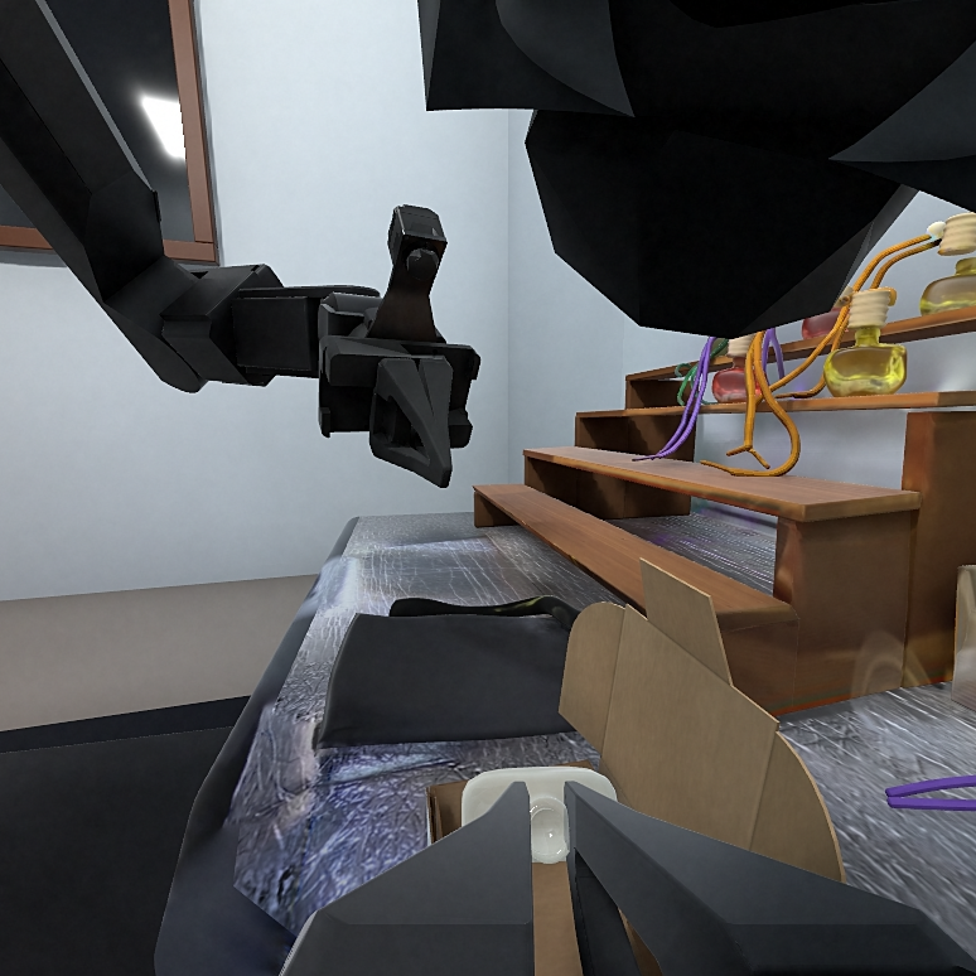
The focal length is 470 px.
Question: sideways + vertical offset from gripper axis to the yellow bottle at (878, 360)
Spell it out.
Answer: right twenty-three centimetres, up sixteen centimetres

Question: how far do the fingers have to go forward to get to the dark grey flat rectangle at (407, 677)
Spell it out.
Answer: sixteen centimetres

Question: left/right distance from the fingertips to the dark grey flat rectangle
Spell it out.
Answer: left six centimetres

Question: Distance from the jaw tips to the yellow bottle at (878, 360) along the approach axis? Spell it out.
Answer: eighteen centimetres

